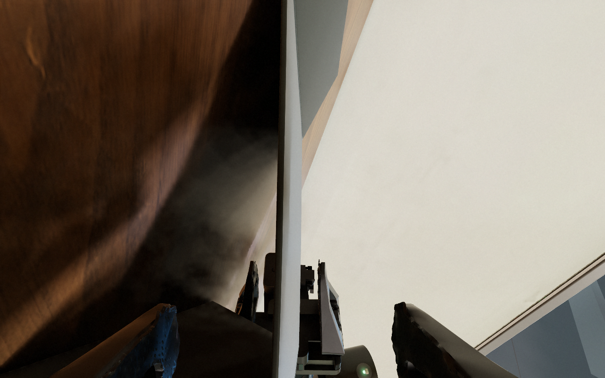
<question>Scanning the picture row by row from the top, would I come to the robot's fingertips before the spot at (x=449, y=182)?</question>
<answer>No.</answer>
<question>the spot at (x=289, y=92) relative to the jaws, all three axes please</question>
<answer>0.001 m right; 0.057 m up; 0.056 m forward.</answer>
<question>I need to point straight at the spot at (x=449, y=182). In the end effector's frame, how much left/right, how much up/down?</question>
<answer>0.194 m right; 0.080 m down.</answer>
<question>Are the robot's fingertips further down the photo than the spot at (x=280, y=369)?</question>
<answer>No.</answer>
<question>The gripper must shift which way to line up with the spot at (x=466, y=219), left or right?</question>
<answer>Right.</answer>
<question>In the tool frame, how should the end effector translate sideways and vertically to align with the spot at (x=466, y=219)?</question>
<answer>0.224 m right; 0.130 m down.</answer>
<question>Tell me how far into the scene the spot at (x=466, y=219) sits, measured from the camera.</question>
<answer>Around 0.429 m.</answer>
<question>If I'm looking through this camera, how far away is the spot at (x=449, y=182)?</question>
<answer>Around 0.411 m.</answer>
